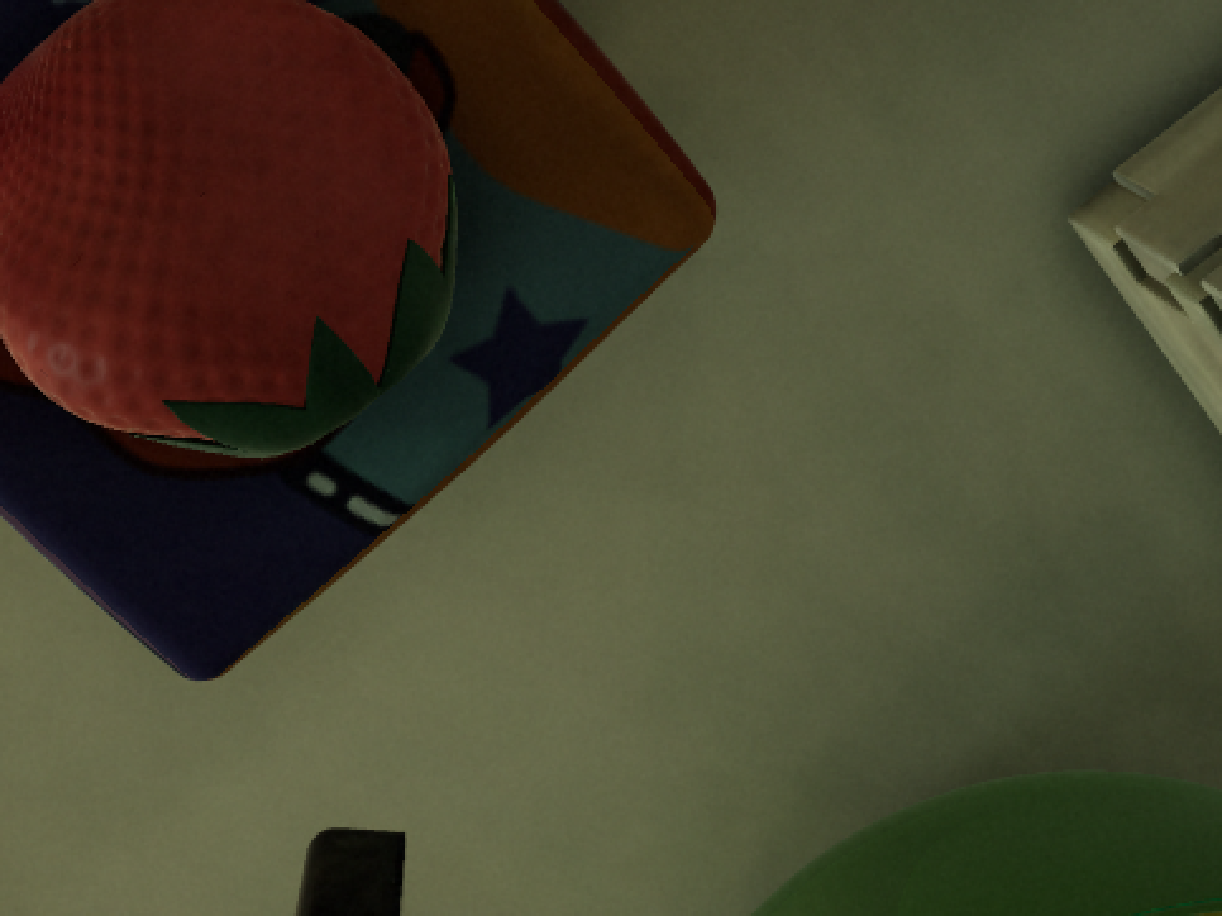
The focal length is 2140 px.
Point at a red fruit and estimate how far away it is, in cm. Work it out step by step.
Pixel: (236, 226)
Opposite edges: (58, 29), (362, 409)
Size in pixels = sqrt((362 - 58)^2 + (409 - 29)^2) = 487 px
Actual size: about 4.3 cm
Depth = focal length * actual size / size in pixels = 2140 * 4.3 / 487 = 18.9 cm
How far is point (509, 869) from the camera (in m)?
0.34
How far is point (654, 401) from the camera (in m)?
0.32
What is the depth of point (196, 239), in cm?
18.4
